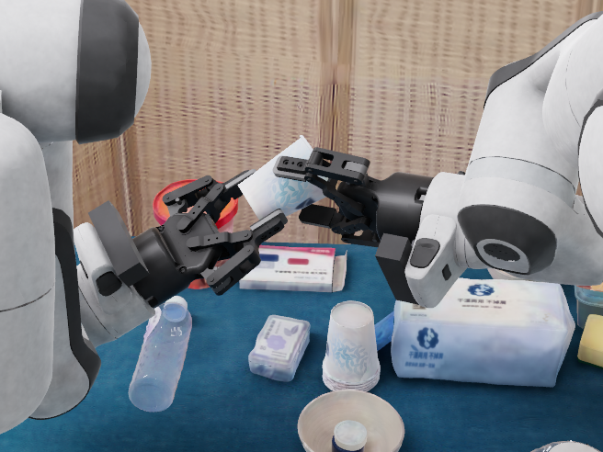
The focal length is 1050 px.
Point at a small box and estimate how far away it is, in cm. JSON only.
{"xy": [278, 333], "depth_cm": 136.8}
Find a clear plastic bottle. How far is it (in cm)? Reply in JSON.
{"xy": [158, 344], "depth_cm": 130.8}
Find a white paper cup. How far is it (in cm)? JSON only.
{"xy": [343, 357], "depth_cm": 129.2}
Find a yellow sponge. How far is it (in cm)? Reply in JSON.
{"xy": [596, 344], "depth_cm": 135.3}
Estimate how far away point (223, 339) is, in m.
1.41
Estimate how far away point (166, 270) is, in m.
1.08
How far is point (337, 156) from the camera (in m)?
1.02
